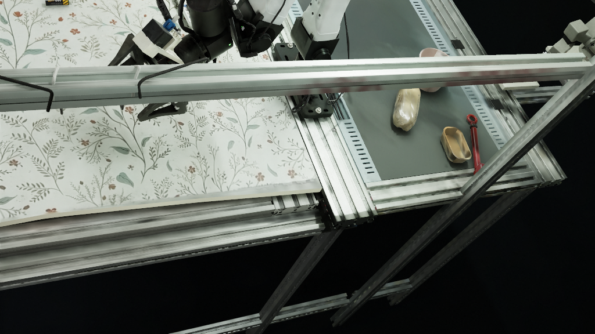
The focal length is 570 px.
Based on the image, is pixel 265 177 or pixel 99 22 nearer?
pixel 265 177

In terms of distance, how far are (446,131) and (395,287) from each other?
657mm

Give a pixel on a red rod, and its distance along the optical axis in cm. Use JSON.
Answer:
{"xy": [477, 163], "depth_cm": 121.3}

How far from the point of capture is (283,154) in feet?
3.542

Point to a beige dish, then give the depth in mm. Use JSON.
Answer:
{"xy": [453, 144], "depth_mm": 1236}

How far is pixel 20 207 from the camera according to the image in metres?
0.863

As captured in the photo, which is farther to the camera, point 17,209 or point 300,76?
point 17,209

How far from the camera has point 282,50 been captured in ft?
3.983

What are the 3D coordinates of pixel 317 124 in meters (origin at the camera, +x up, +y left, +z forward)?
(0.087, -0.041, 1.156)

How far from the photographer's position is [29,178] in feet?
2.934

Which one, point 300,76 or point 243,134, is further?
point 243,134

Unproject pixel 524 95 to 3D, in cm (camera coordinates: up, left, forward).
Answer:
(18.0, -57.0, 142.9)

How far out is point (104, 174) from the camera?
0.940m

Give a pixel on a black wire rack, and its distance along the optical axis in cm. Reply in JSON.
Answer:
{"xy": [157, 74], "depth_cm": 59.4}

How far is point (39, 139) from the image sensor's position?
939mm

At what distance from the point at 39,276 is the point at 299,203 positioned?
44.8 centimetres

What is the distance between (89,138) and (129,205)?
0.147 metres

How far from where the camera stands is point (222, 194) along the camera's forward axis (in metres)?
0.987

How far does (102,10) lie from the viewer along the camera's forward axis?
1146 mm

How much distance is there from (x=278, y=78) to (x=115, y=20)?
0.629 metres
